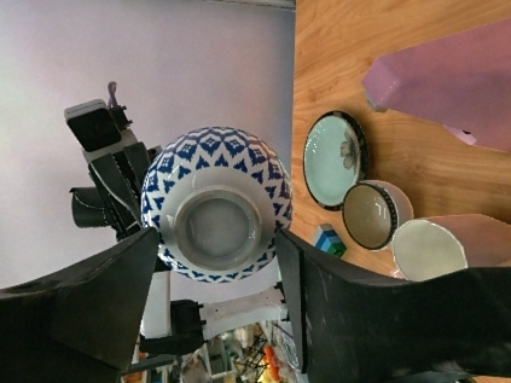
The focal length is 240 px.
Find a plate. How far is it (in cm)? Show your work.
Position in the image: (330, 145)
Edge pixels: (332, 115), (332, 205)
Apparent size = 205 - 115 = 90 px
Actual size ≈ 19.4 cm
Distance = focal length × actual size / apparent size = 240 × 19.4 / 90 = 51.7 cm
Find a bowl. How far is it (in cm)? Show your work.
Position in the image: (375, 233)
Edge pixels: (369, 183), (369, 250)
Apparent size = 250 - 183 = 67 px
Actual size ≈ 11.2 cm
Distance = focal length × actual size / apparent size = 240 × 11.2 / 67 = 40.1 cm
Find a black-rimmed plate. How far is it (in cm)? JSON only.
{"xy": [356, 129], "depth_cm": 46.4}
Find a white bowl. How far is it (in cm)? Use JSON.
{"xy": [390, 189], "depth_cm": 36.7}
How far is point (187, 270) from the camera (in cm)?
15.4
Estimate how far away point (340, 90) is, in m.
0.531
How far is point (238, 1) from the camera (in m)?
0.661
